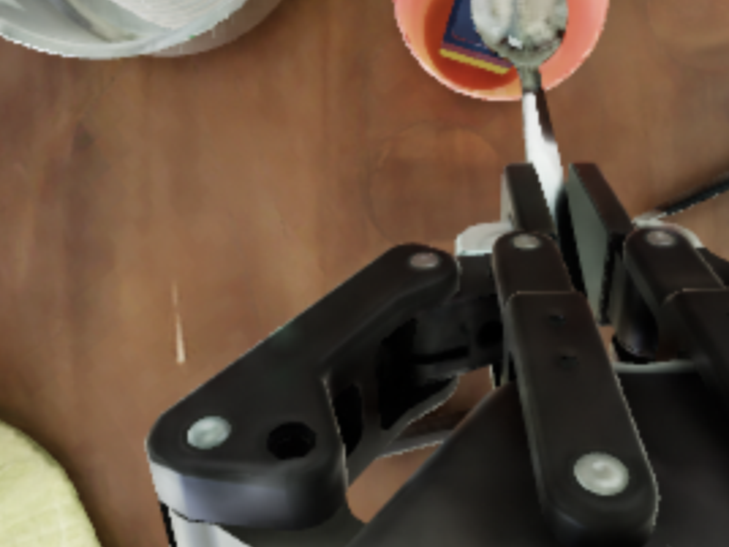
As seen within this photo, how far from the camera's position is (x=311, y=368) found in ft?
0.330

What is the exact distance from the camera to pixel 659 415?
0.091 metres

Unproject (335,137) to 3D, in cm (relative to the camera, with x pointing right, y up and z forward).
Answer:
(-1.2, 6.5, 34.2)

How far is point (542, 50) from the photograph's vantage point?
0.207 m

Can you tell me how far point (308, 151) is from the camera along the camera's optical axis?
0.344 m

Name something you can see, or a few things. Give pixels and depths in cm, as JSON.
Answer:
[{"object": "utensil", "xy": [510, 14], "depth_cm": 21.3}]

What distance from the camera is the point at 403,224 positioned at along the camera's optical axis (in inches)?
13.63

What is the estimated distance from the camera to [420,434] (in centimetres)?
33.9

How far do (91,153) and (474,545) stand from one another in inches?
12.56

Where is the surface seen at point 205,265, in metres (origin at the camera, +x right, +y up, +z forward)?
(-0.074, 0.006, 0.356)

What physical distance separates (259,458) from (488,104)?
0.276m

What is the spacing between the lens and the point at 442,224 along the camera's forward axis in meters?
0.345

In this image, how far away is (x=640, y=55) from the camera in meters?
0.325

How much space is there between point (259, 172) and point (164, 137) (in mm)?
47
